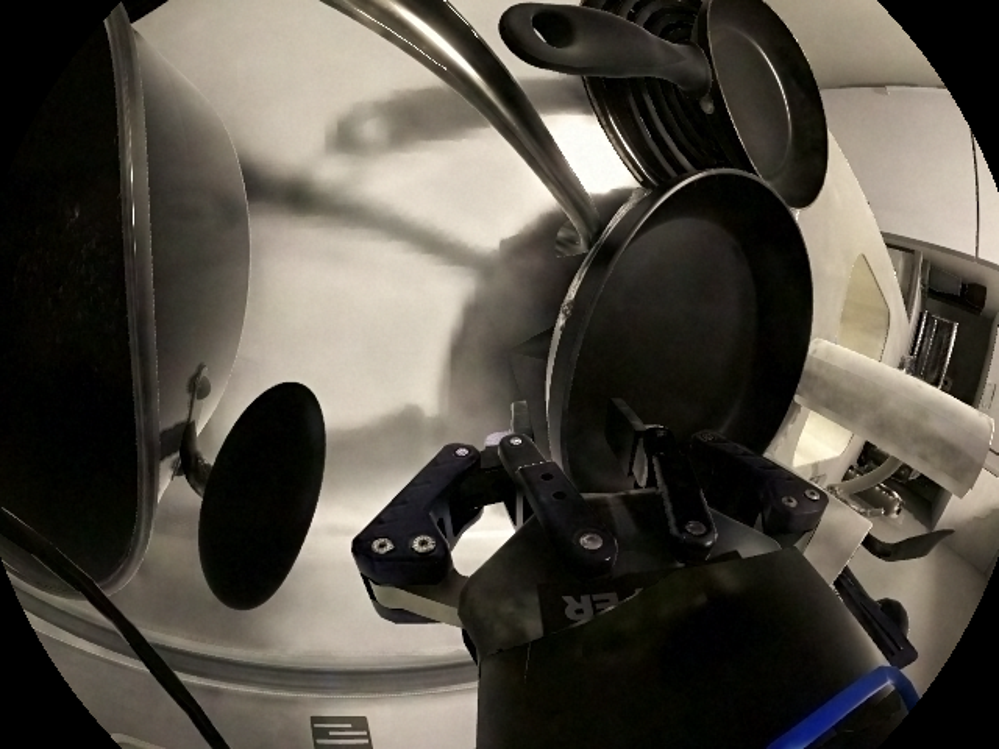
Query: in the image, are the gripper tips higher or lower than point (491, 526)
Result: Higher.
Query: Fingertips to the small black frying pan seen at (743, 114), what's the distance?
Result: 0.289 meters.
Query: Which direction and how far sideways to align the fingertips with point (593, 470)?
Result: Right 0.038 meters.
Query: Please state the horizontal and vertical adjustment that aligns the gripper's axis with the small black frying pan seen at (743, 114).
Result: Right 0.170 meters and up 0.214 meters.
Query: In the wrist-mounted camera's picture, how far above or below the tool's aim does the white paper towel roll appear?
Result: Down 0.043 meters.
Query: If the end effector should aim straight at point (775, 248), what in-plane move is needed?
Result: Right 0.195 meters and up 0.100 meters.
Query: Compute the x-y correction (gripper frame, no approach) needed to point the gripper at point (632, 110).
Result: Right 0.052 meters and up 0.176 meters.
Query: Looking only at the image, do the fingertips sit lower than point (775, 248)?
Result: Yes.
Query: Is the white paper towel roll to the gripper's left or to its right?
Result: Right.
